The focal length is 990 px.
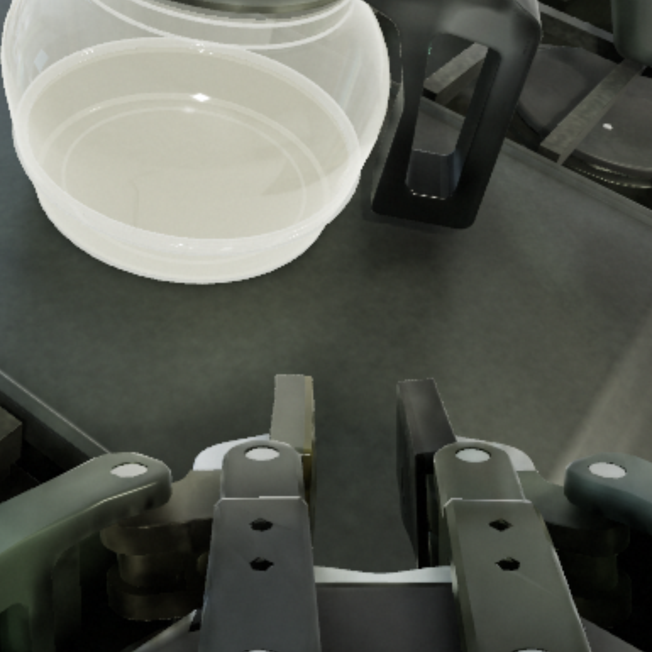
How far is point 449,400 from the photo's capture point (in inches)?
12.16

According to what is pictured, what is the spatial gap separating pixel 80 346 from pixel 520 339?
0.14 m

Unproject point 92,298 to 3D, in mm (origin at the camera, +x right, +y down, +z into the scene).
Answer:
(-73, -9, 310)

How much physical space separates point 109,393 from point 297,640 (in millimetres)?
196

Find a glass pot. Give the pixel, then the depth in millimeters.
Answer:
(265, 107), 273 millimeters

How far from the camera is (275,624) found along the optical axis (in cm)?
10.2

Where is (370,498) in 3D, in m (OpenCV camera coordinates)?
(0.012, 0.047, 0.279)

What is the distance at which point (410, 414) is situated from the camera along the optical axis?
0.576 feet

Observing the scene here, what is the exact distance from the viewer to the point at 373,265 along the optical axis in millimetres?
346

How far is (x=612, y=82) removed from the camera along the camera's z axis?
459 millimetres

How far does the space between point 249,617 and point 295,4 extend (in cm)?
19.9

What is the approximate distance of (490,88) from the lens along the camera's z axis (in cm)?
30.7

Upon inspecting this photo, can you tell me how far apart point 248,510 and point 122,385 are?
17.3cm

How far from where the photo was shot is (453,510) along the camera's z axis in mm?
125

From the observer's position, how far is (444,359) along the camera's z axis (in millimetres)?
320
